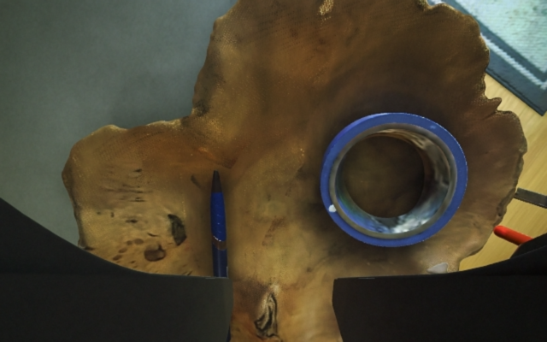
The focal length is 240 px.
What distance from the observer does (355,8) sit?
138 millimetres

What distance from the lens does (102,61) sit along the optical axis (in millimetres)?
175

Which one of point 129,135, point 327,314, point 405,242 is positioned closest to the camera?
point 129,135

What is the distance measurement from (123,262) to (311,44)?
18.6 cm

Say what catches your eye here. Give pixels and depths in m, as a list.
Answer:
- blue tape roll (439, 146): 0.155 m

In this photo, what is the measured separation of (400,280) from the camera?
0.046 meters

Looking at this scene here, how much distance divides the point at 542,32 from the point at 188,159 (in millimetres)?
1457

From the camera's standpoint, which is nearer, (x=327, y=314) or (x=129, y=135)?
(x=129, y=135)

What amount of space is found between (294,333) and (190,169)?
148 millimetres

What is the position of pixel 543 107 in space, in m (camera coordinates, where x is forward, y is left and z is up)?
(0.999, -1.126, 0.266)

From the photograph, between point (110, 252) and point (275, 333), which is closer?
point (110, 252)

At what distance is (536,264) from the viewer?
2.4cm

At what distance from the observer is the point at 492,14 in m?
0.911

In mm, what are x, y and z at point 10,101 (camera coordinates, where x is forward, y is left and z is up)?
(175, 193, 51)

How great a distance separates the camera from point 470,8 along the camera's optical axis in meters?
0.900

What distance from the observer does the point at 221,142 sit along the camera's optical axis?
0.160 metres

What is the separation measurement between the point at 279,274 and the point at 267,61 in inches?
6.23

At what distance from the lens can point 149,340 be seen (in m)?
0.034
